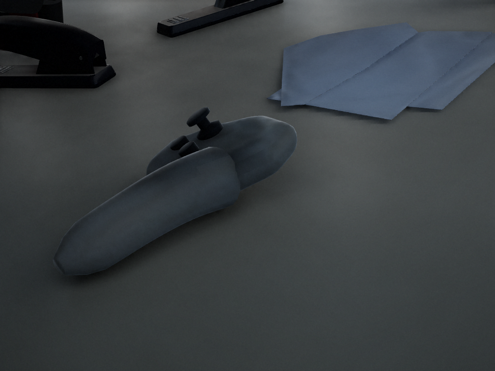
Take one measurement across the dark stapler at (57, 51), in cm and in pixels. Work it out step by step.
Actual size ≈ 7.8 cm
Edge pixels: (11, 51), (105, 51)
Size in the image = 105 - 11 = 94 px
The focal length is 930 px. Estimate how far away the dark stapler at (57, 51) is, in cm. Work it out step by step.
Depth = focal length × actual size / size in the image = 930 × 7.8 / 94 = 77.2 cm
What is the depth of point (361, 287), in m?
0.41
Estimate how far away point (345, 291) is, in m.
0.41
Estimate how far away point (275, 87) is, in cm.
67.0
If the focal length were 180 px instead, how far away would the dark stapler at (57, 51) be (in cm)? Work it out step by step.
Depth = focal length × actual size / size in the image = 180 × 7.8 / 94 = 14.9 cm
